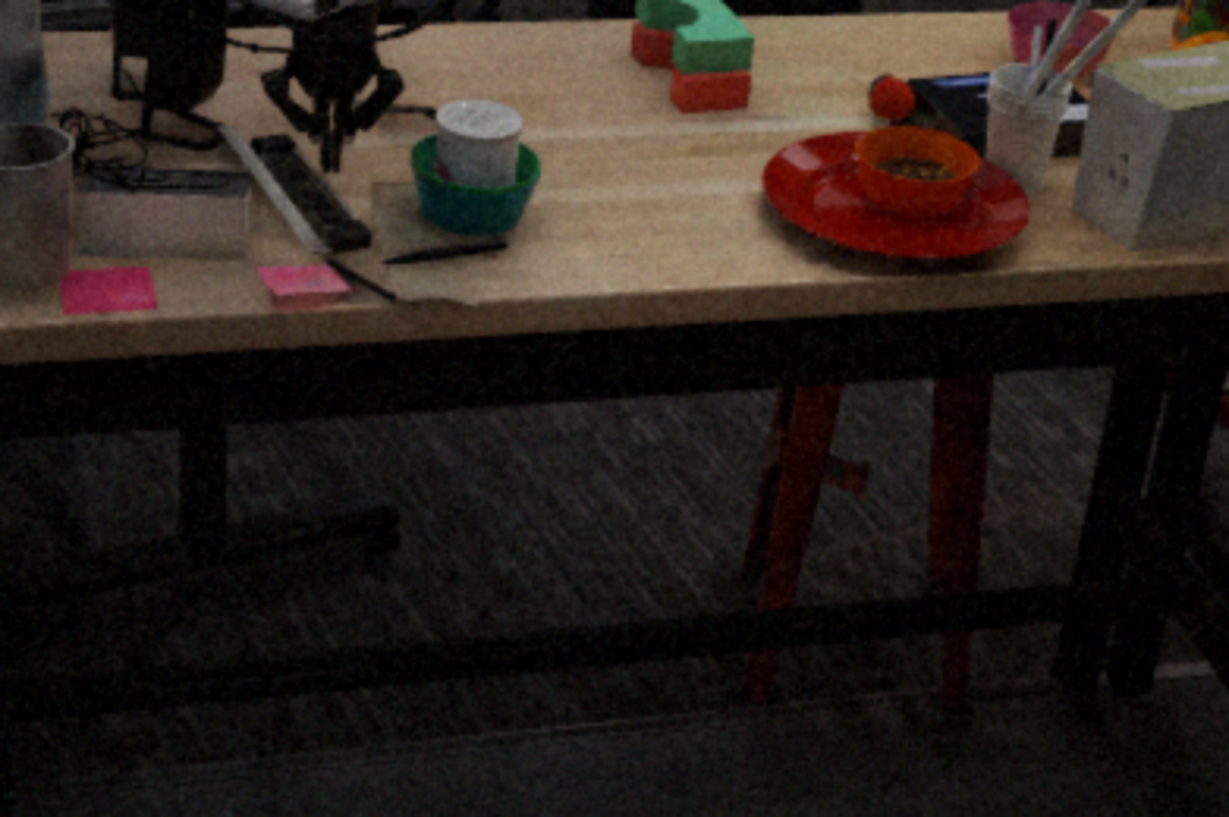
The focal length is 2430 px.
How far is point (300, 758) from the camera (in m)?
3.093
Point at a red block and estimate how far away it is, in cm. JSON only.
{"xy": [689, 95], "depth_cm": 248.4}
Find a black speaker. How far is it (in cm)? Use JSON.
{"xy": [171, 89], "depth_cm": 229.0}
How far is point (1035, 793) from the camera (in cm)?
316.0
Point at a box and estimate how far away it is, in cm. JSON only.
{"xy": [1186, 117], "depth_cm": 225.2}
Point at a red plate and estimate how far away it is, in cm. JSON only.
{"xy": [812, 183], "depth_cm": 236.7}
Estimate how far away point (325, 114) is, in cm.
220.8
